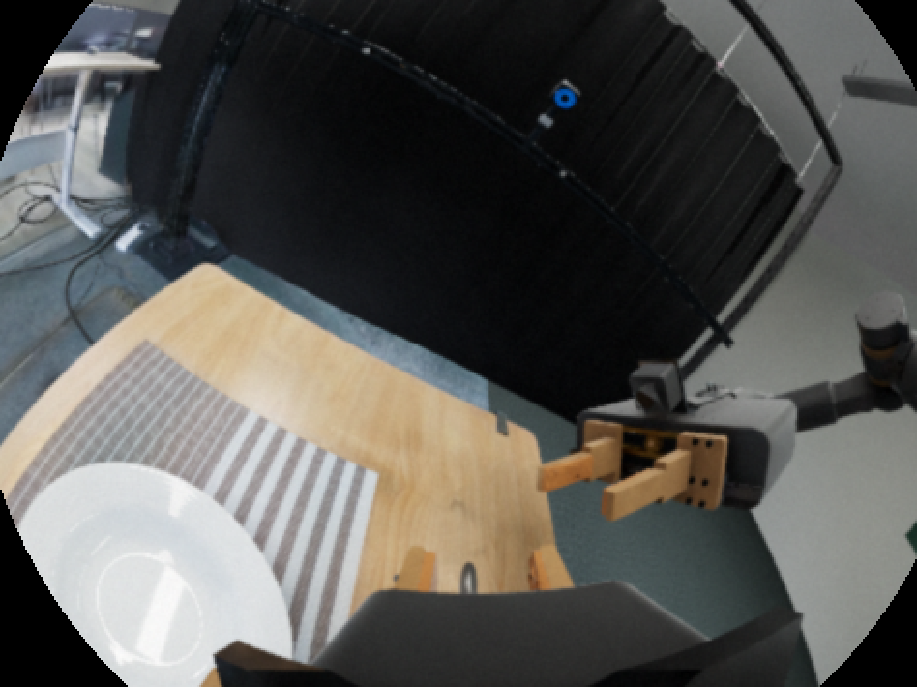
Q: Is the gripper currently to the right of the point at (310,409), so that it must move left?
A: yes
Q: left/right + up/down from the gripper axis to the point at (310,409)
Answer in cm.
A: left by 18.4 cm, down by 3.7 cm
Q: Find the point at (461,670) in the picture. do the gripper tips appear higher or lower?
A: higher
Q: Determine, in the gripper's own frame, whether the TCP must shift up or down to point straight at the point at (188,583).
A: down
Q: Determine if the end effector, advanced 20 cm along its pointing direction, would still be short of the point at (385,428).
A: yes
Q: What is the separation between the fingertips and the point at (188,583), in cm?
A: 24.1 cm
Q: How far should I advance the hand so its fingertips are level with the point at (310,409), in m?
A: 0.263 m
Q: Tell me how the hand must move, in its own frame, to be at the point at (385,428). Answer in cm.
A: left by 10.8 cm, down by 7.0 cm, forward by 30.9 cm
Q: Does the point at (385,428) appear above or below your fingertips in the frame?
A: above
